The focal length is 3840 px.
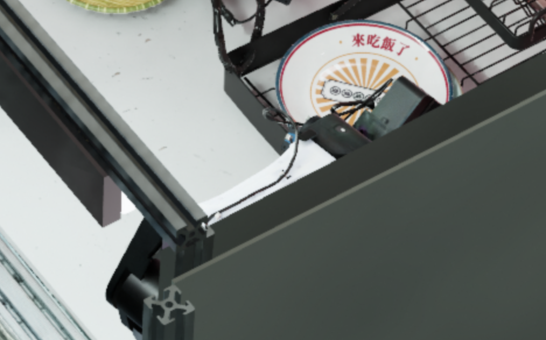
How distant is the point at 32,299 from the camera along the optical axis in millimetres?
4182

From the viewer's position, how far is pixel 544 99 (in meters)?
3.16

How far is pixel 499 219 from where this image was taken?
3.25m

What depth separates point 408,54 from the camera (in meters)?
4.34

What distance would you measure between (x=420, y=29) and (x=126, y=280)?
87.5cm

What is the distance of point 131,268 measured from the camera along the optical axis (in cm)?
367.2

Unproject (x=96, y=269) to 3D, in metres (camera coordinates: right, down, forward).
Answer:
(-0.194, 0.109, 4.197)

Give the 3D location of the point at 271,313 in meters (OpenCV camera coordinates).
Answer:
(-0.001, 0.117, 3.128)

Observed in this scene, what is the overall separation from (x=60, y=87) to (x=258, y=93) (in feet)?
4.14

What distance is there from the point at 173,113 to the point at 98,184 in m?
1.26

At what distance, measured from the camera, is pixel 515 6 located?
448.1cm

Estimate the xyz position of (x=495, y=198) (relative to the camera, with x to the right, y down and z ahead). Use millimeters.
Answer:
(186, 24, 3221)

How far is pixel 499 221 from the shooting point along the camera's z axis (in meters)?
3.25

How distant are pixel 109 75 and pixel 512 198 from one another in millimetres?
1213

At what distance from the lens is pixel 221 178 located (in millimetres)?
4290

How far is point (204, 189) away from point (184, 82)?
6.30 inches

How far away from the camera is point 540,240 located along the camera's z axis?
332.0cm
